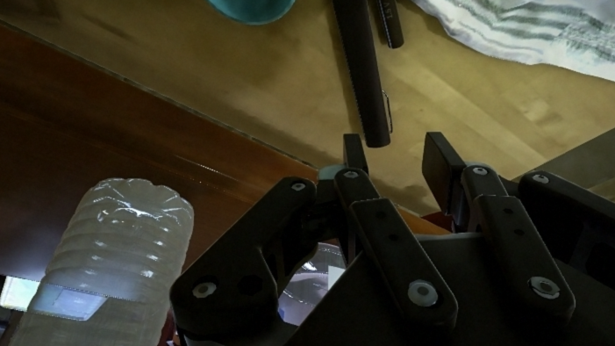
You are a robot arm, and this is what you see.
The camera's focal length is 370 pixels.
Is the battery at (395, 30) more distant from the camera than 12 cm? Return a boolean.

true

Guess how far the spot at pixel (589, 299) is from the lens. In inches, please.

Approximately 3.0 in.

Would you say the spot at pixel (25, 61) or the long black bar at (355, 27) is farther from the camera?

The more distant is the long black bar at (355, 27).

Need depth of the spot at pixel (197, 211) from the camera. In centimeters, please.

Close to 25.3 cm.

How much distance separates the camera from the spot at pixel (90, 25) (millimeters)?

326 mm or so.

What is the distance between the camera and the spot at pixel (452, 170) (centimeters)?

Roughly 13.1 cm.

